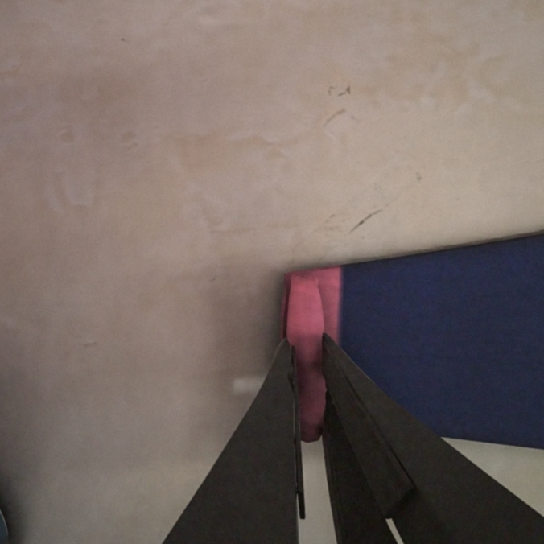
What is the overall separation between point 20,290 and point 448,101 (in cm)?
20.2

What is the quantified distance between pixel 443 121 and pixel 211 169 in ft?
0.34

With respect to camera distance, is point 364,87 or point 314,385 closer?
point 314,385

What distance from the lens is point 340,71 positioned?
0.10m

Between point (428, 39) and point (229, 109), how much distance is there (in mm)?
92

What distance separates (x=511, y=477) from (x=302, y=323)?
0.11 metres

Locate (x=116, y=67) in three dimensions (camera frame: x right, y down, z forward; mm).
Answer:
(-69, -91, 102)

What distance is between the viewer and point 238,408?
0.10 m

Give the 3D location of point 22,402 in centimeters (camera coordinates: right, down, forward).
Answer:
(-10.6, 5.5, 10.1)

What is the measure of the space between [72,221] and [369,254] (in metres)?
0.13

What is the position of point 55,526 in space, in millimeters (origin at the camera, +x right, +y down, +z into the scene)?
(-90, 106, 100)

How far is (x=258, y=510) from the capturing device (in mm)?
30

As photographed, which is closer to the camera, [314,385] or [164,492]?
[314,385]

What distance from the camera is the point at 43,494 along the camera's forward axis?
3.94 inches

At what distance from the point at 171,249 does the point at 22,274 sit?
2.57 inches

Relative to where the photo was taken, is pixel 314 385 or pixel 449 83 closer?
pixel 314 385

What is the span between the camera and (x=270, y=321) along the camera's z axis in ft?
0.32

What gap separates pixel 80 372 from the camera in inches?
3.95

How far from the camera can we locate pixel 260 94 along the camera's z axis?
100 millimetres

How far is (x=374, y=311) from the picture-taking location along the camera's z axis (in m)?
0.09

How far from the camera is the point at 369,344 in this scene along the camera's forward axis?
0.09 meters
